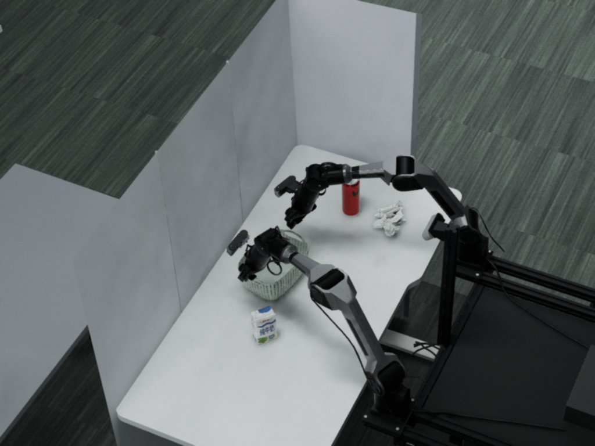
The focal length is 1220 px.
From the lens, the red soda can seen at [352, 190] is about 3.81 meters away.
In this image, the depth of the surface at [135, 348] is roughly 3.42 meters.
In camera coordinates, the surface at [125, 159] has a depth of 5.22 meters.
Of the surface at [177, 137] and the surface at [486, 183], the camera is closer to the surface at [177, 137].
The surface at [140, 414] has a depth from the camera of 3.40 meters.
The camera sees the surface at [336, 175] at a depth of 3.49 meters.
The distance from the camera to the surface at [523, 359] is 3.49 meters.
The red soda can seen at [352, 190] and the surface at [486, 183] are 1.37 meters apart.
